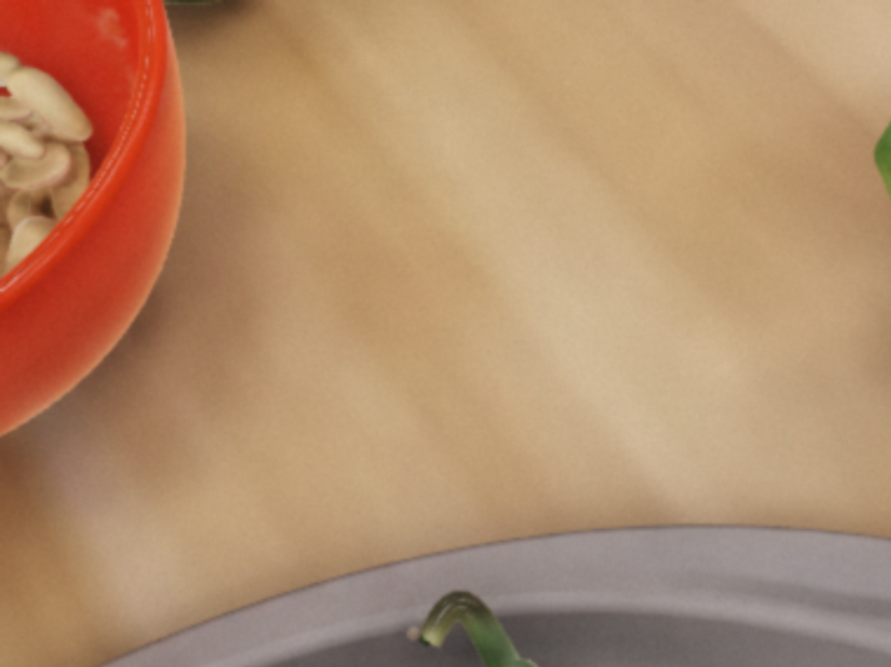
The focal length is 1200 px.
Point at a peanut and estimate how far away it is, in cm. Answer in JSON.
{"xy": [64, 118], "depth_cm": 21.2}
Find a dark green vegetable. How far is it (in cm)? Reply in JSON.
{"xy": [492, 635], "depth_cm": 16.2}
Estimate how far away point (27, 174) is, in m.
0.209
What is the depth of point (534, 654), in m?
0.180
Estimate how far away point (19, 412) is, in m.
0.177
